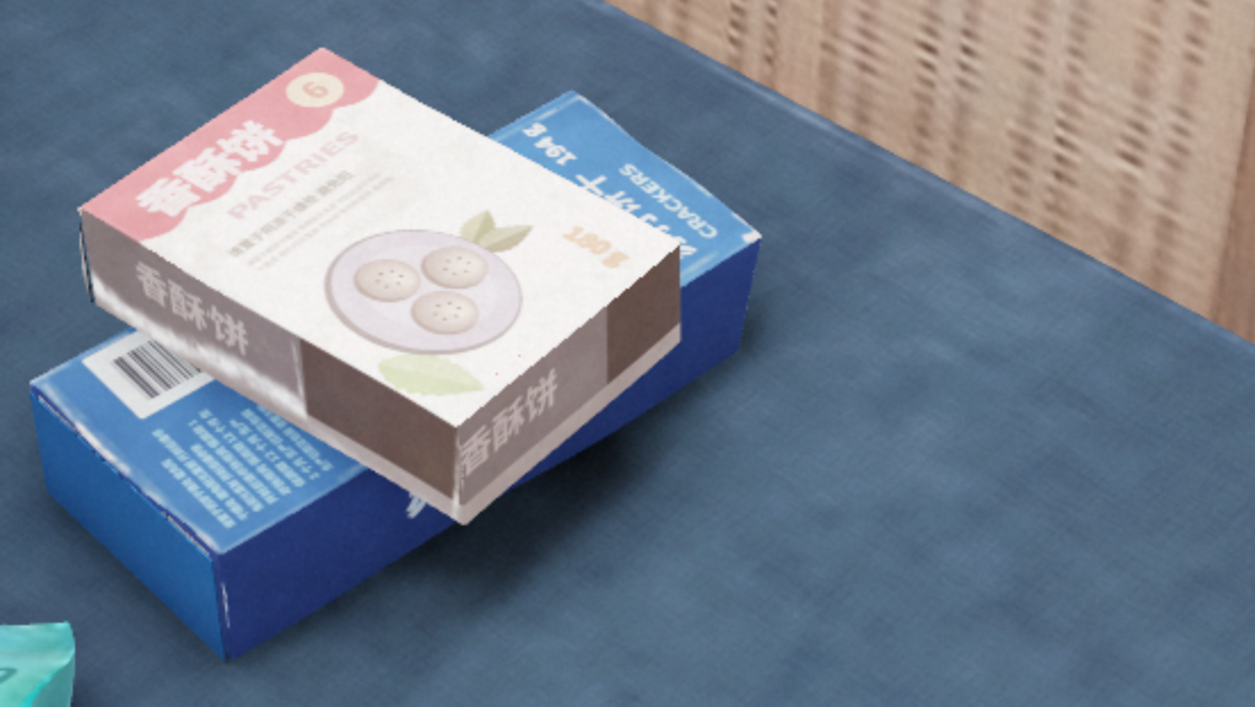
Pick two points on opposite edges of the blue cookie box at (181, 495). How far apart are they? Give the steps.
True span: about 10.9 cm
Edges: (31, 406), (345, 593)
Apparent span = sqrt((345 - 31)^2 + (593 - 406)^2) = 365 px
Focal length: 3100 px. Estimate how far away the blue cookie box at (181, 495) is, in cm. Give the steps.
Distance = focal length * true span / apparent span = 3100 * 10.9 / 365 = 92.6 cm
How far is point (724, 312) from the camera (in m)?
0.988
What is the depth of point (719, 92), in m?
1.107
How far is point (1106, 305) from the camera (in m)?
1.025
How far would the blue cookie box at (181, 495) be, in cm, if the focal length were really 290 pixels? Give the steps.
Distance = focal length * true span / apparent span = 290 * 10.9 / 365 = 8.7 cm
